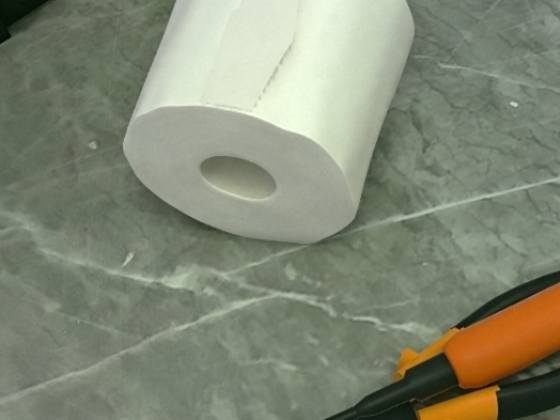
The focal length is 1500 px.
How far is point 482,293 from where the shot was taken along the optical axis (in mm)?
670

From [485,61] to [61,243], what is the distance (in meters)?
0.229

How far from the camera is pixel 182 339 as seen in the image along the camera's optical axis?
0.698 meters

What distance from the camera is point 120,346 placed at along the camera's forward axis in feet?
2.312

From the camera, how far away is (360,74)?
2.160 ft

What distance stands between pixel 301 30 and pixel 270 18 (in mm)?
14

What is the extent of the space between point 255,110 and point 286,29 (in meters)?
0.042

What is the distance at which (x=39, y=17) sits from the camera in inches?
33.03

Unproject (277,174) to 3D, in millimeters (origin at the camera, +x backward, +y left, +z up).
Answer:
(-660, 1, 16)

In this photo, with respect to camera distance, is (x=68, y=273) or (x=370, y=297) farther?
(x=68, y=273)

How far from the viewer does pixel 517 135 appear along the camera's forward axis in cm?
71.2

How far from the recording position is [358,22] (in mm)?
663

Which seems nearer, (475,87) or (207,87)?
(207,87)

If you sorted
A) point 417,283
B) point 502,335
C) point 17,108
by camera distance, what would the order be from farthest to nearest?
point 17,108 > point 417,283 > point 502,335

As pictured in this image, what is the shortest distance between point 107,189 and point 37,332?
8.4 centimetres

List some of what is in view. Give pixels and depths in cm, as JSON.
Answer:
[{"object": "white paper towel roll", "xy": [304, 97], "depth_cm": 63.4}]

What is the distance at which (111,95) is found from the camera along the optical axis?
793 millimetres

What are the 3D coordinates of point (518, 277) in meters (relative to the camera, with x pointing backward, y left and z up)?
(-0.670, -0.107, -0.030)
